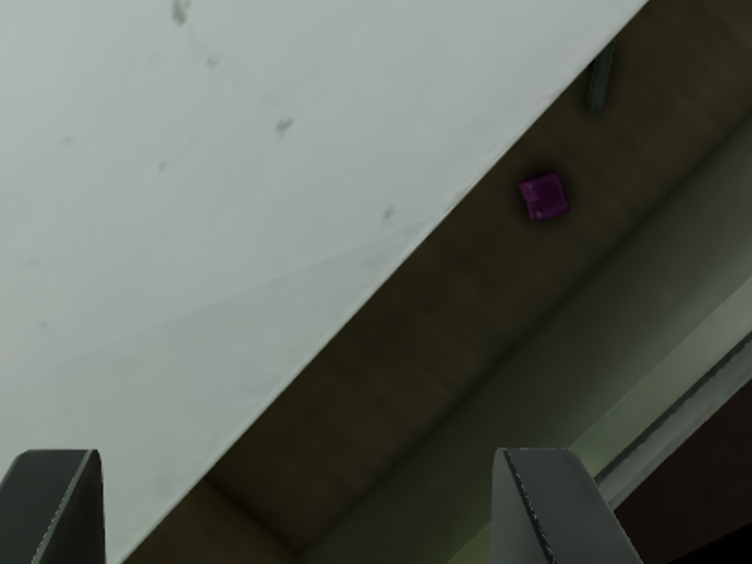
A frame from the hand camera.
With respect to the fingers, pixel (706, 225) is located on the right.
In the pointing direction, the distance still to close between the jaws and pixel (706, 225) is fifteen inches.
